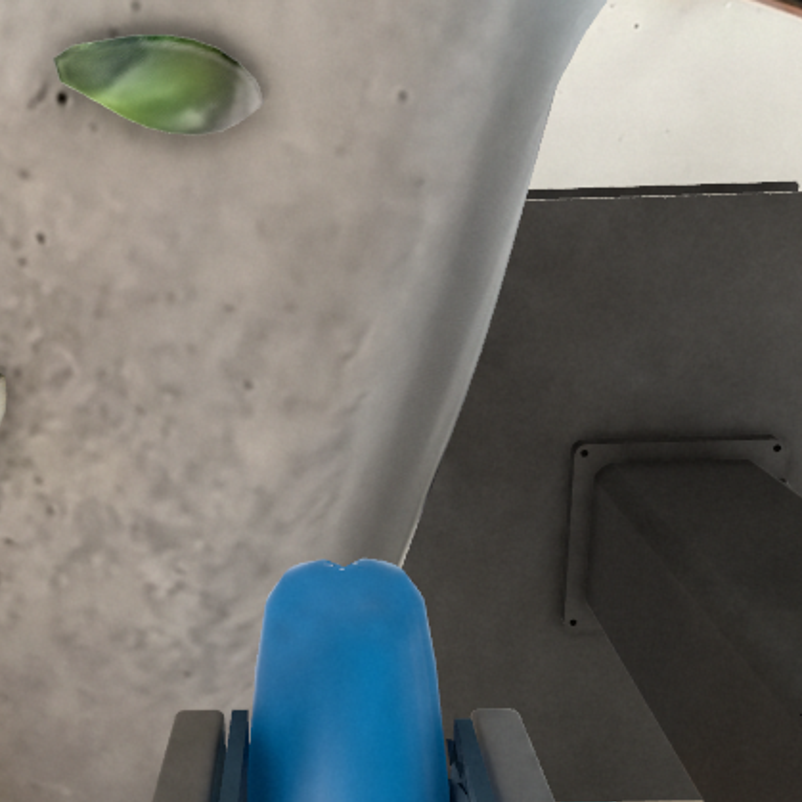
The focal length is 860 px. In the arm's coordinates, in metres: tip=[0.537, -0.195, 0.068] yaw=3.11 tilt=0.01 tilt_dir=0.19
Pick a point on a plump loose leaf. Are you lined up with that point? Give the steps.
Plump loose leaf: at (175, 96)
Where the gripper would land: (335, 509)
Gap right in the picture ≈ -0.030 m
Gap up in the picture ≈ 0.085 m
Picture right, in the arm's axes = (cos(yaw), sin(yaw)) = (cos(3.11), sin(3.11)) = (-1.000, 0.032)
Picture up, in the arm's axes = (-sin(yaw), cos(yaw)) = (-0.032, -1.000)
Move = gap right · picture right + gap up · picture up = -0.030 · (-1.000, 0.032) + 0.085 · (-0.032, -1.000) = (0.027, -0.086) m
Target = tip + move = (0.537, -0.195) + (0.027, -0.086) = (0.564, -0.281) m
Distance to move = √(0.027² + (-0.086)²) = 0.090 m
Lined up (within 0.02 m)? 0.090 ≥ 0.02, so no
